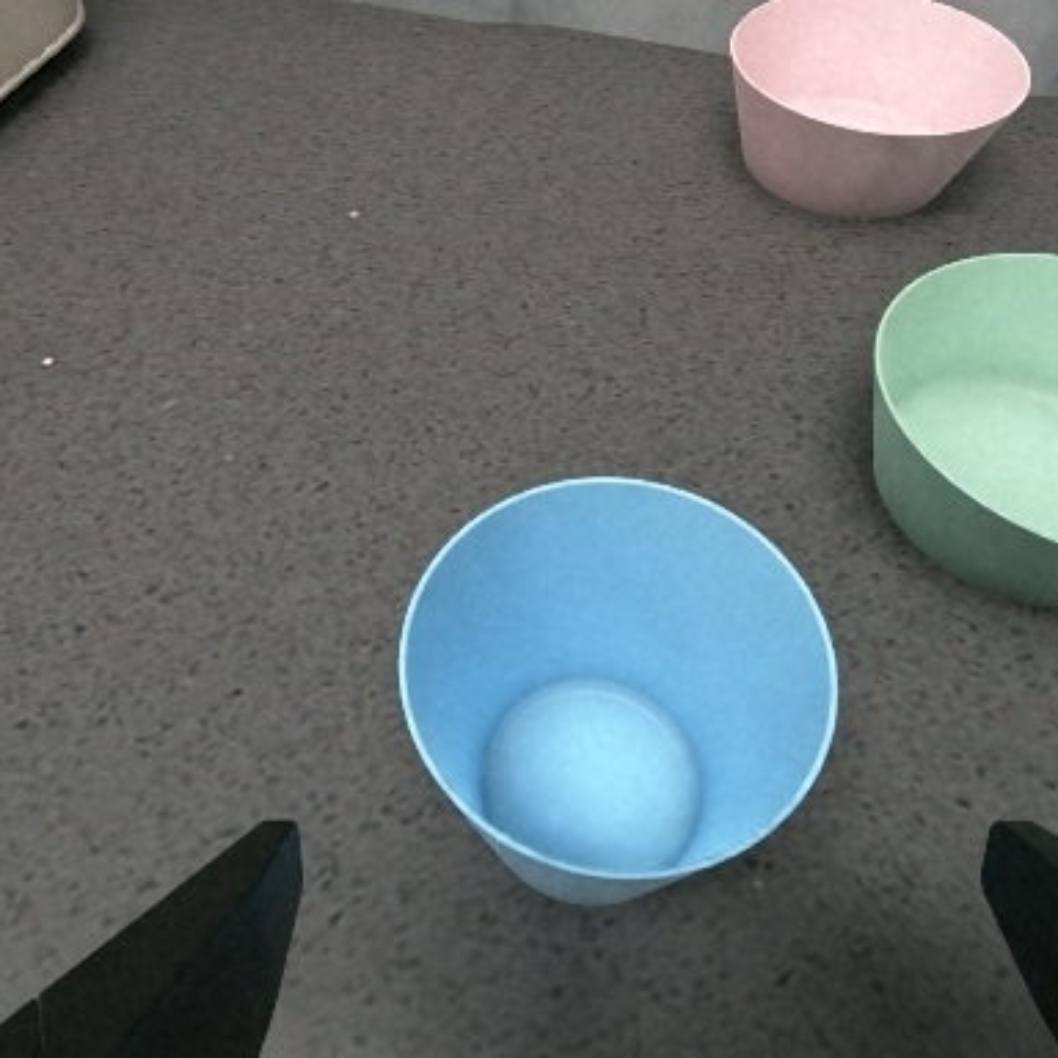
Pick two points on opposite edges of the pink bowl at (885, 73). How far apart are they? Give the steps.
True span: about 10.4 cm
Edge pixels: (739, 110), (1013, 110)
Apparent span = 1013 - 739 = 274 px
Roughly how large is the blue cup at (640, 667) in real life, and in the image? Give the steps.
True span: about 7.6 cm
Edge pixels: (430, 773), (807, 584)
Apparent span = sqrt((807 - 430)^2 + (773 - 584)^2) = 422 px
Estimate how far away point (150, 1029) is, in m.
0.07
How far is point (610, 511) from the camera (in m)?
0.17
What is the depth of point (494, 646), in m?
0.19
